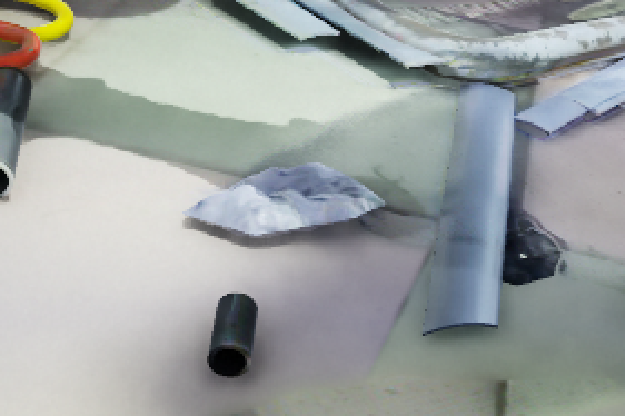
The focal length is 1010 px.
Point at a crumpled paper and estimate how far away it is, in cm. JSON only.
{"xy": [285, 192], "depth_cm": 51.6}
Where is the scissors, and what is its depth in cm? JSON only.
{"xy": [32, 41], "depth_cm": 61.1}
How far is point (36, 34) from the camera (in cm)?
62.7
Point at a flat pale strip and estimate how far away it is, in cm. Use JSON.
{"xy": [296, 23], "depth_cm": 69.0}
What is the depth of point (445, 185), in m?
0.58
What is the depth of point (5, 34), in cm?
61.7
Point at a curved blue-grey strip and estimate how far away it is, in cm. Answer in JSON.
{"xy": [479, 230], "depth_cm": 54.1}
